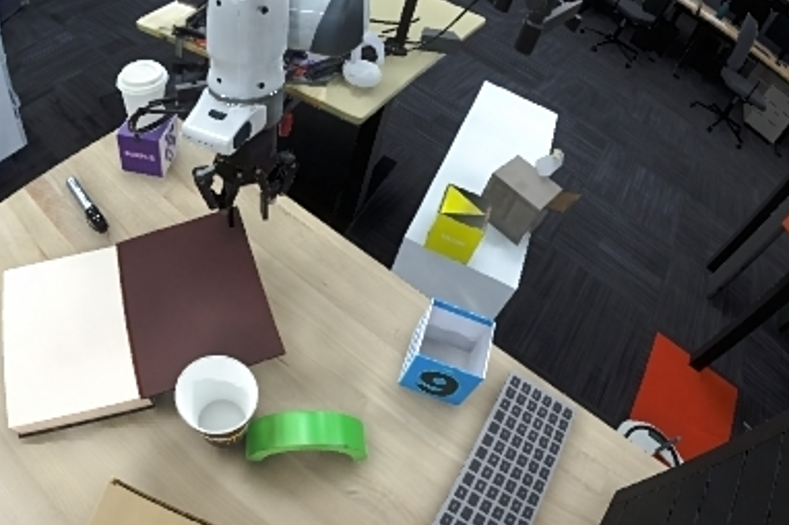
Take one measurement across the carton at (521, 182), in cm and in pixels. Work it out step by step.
Actual size ≈ 16.2 cm
Opposite edges: (507, 163), (544, 214)
Size in pixels = √((544 − 507)² + (214 − 163)²) = 63 px
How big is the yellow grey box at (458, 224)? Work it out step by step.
Actual size ≈ 16.0 cm
Opposite edges: (446, 255), (472, 192)
Size in pixels = √((472 − 446)² + (255 − 192)²) = 68 px
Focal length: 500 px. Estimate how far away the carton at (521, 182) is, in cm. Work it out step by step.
Depth = focal length × actual size ÷ size in pixels = 500 × 16.2 ÷ 63 = 128.6 cm
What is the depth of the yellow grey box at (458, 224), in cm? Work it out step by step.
Depth = focal length × actual size ÷ size in pixels = 500 × 16.0 ÷ 68 = 117.6 cm
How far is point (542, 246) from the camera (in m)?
2.197
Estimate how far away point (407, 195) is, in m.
2.180
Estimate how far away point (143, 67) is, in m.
0.671
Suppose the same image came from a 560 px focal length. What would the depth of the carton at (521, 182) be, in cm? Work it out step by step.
Depth = focal length × actual size ÷ size in pixels = 560 × 16.2 ÷ 63 = 144.0 cm
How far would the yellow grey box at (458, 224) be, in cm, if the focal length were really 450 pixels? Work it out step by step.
Depth = focal length × actual size ÷ size in pixels = 450 × 16.0 ÷ 68 = 105.9 cm
